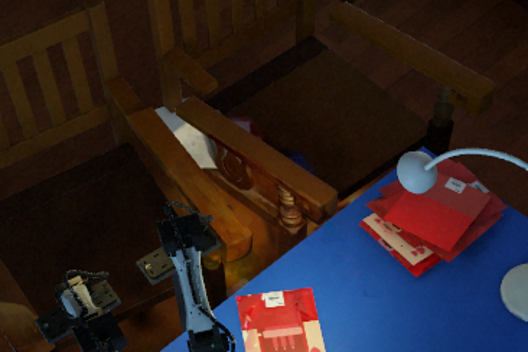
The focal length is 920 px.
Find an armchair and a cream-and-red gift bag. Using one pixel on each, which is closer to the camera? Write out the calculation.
Armchair: pixel (323, 143), depth ≈ 291.8 cm
Cream-and-red gift bag: pixel (279, 351), depth ≈ 226.3 cm
Comparison: 226.3 < 291.8
Answer: cream-and-red gift bag
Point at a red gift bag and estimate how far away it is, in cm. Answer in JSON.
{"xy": [443, 202], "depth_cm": 235.1}
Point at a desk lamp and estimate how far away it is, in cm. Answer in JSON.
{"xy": [417, 175], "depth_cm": 199.1}
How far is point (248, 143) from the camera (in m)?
2.576
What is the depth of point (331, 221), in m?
2.458
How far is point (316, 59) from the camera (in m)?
3.124
